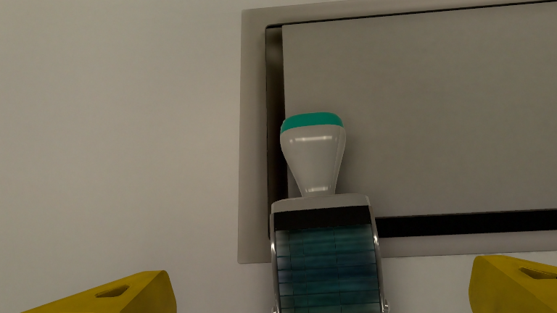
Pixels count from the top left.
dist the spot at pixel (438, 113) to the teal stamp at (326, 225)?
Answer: 8.3 cm.
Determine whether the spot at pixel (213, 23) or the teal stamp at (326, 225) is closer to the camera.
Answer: The teal stamp at (326, 225).
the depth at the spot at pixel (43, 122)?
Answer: 20.2 cm.
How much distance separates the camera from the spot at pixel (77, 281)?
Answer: 16.7 cm.
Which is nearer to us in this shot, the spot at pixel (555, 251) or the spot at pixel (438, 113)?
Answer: The spot at pixel (555, 251).
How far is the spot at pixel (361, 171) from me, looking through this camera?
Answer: 17.4 cm.
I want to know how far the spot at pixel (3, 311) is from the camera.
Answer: 16.5 cm.
